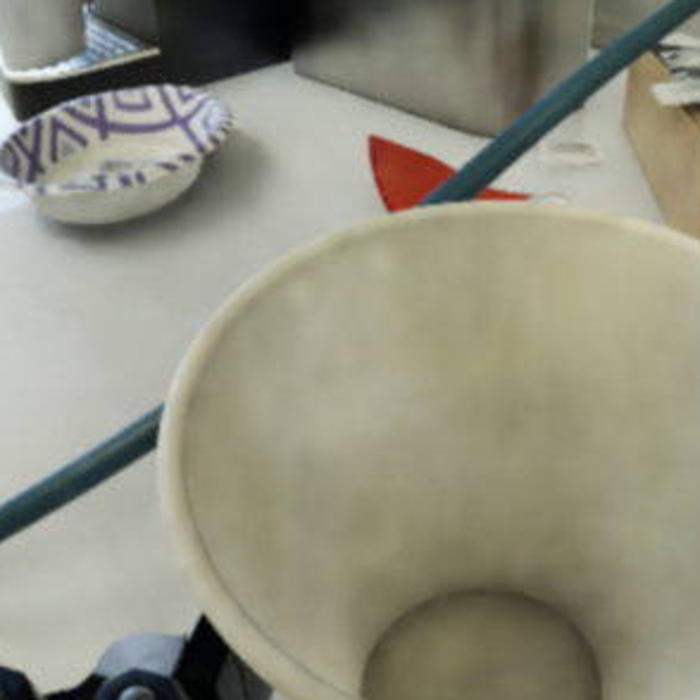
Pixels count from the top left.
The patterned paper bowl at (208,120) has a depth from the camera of 371 mm.
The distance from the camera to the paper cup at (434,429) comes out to 135 mm.
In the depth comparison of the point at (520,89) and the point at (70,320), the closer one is the point at (70,320).
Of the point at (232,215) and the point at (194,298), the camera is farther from the point at (232,215).
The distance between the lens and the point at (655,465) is 117 mm.
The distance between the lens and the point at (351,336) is 113 mm.
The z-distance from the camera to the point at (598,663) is 148 mm.
